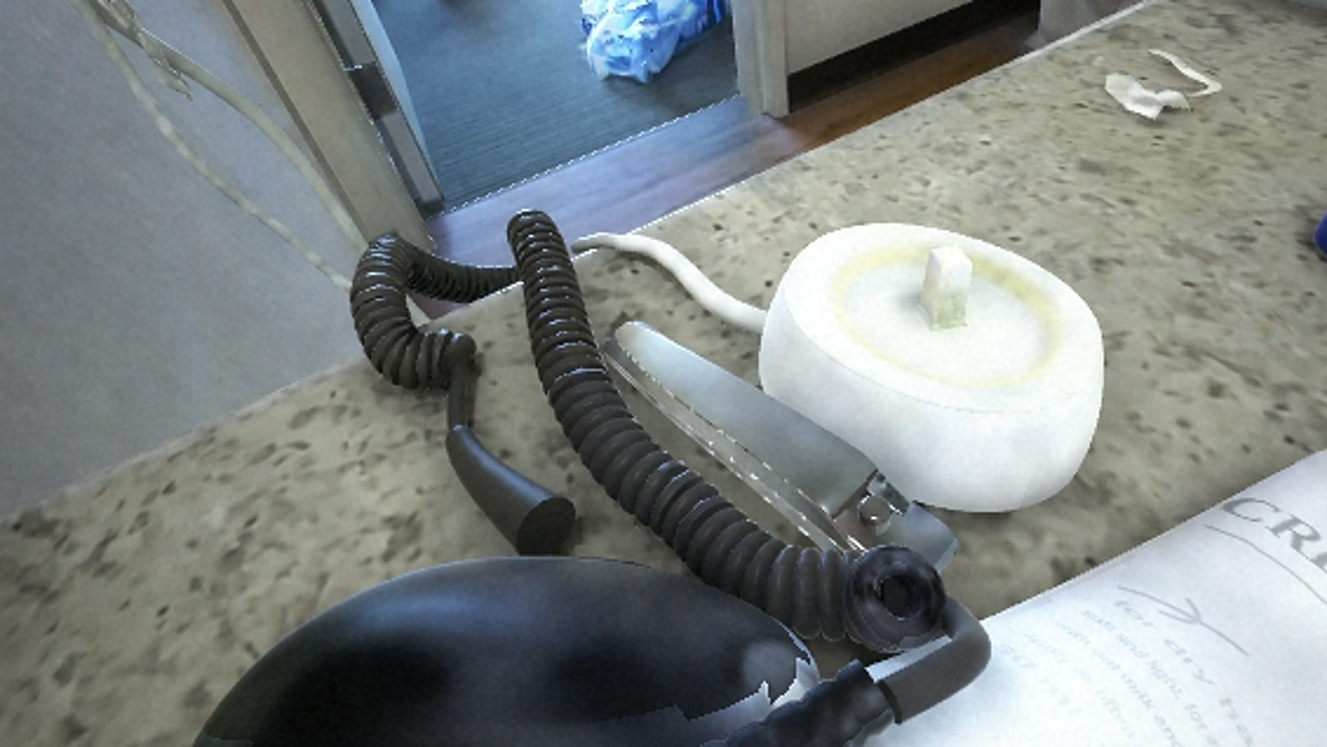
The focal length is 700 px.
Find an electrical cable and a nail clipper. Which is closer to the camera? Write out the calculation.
Electrical cable: pixel (85, 8), depth ≈ 19.1 cm
Nail clipper: pixel (806, 485), depth ≈ 11.1 cm
Compare the depths: 11.1 < 19.1
Closer: nail clipper
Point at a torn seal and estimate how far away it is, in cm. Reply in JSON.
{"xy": [1140, 102], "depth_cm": 19.8}
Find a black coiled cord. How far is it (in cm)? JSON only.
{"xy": [780, 593], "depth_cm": 9.6}
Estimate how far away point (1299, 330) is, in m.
0.139
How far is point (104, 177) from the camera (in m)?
0.330
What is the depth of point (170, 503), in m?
0.136
